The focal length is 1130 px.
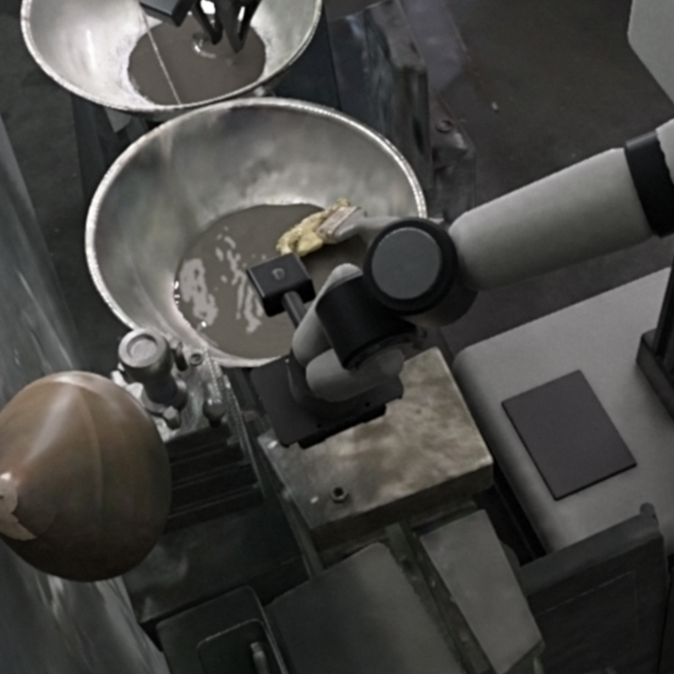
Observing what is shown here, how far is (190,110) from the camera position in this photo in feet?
3.838

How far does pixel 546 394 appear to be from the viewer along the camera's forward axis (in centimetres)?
184.2

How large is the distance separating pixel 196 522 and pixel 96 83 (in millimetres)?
548

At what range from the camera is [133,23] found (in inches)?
53.54

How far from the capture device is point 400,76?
186.2 centimetres

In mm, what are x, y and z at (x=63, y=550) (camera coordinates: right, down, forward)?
(-183, 146, 795)

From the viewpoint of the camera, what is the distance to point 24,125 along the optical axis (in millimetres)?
2570

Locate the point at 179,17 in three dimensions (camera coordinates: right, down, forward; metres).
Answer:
(-0.151, -0.314, 1.170)

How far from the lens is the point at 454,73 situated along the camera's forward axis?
2.546m

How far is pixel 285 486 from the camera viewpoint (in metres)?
0.996

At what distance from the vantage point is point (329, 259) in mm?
1158
